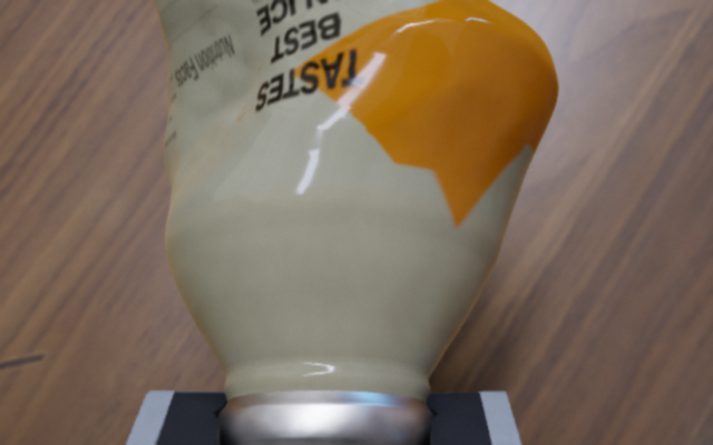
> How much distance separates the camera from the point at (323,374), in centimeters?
11.8 centimeters.
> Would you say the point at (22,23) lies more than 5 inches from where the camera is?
Yes.
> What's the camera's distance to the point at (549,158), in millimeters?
230 millimeters.
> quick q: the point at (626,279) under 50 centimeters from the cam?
Yes.
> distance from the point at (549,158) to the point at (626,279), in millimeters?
43 millimeters.
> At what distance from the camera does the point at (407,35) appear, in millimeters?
114 millimeters.
